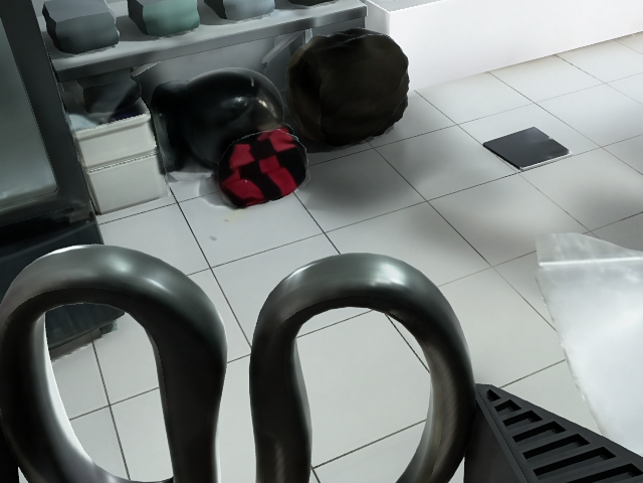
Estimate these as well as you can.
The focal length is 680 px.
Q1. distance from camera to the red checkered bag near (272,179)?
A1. It's 1.82 metres away.

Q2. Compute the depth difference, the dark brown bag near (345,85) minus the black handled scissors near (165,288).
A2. It's 1.81 metres deeper.

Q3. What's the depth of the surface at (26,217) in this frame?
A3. Maybe 1.24 metres.

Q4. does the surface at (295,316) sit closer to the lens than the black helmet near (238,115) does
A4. Yes.

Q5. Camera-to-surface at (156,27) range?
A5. About 1.60 metres.

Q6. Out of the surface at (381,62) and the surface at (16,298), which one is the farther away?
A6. The surface at (381,62), by depth.

